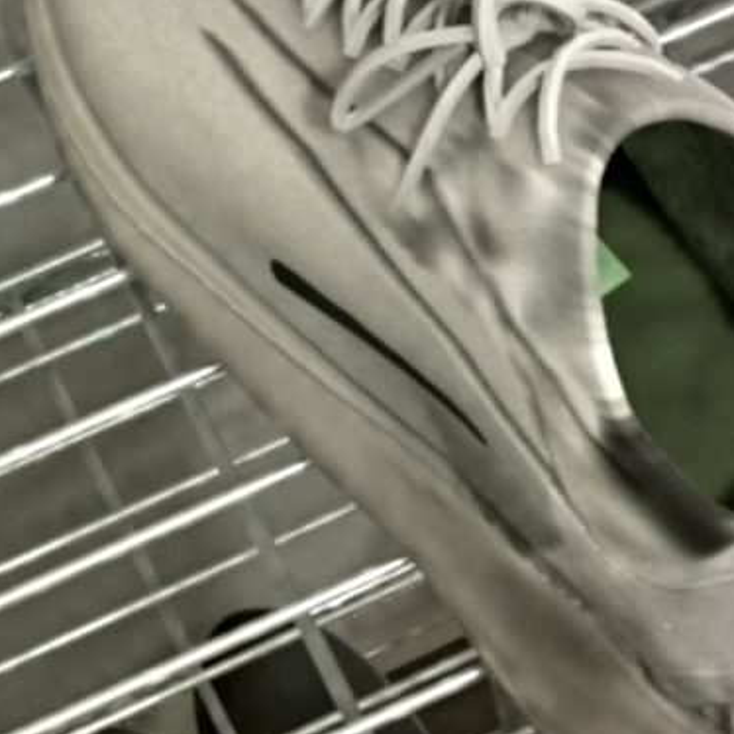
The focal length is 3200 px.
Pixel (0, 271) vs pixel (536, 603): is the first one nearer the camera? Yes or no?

no

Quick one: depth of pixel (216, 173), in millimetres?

681 millimeters

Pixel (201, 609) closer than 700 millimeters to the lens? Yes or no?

no

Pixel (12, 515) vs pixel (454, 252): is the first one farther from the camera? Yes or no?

yes

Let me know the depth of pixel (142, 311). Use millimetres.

729 millimeters

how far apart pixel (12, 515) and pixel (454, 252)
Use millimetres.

643 millimeters

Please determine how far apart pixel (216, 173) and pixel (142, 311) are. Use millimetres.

59 millimeters

